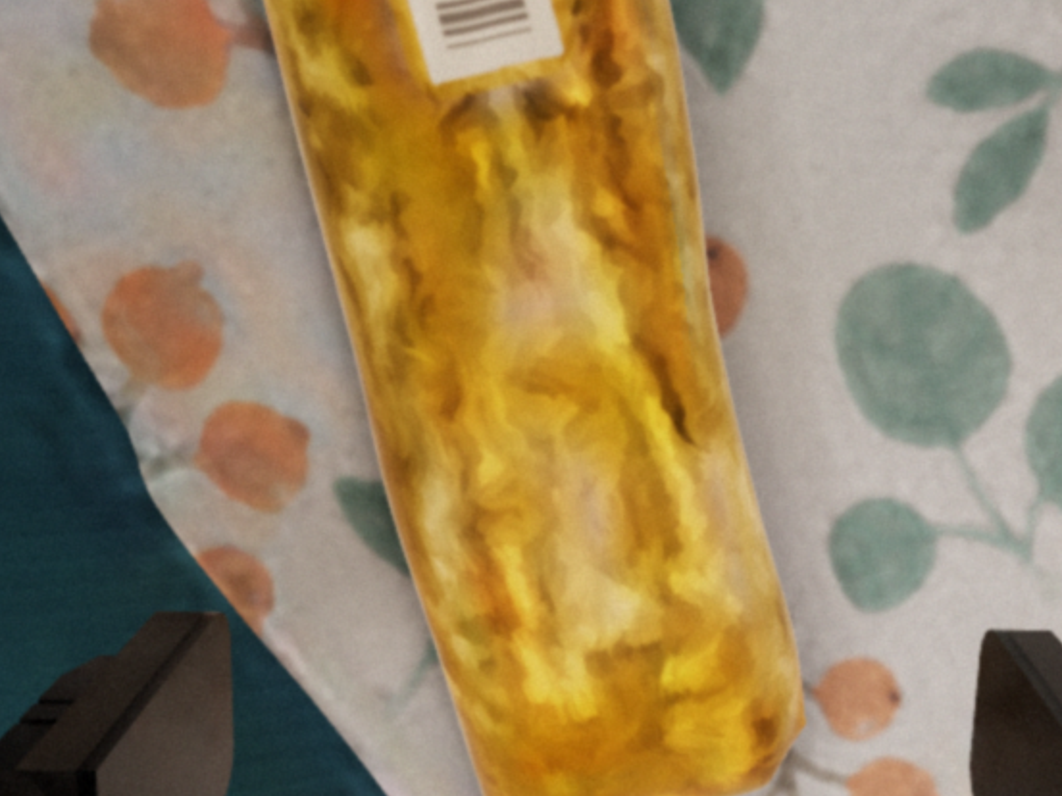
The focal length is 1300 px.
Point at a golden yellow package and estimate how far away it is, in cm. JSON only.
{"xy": [543, 212], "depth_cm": 21.1}
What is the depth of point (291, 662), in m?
0.254
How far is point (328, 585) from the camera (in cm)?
25.1
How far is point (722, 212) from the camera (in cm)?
24.0
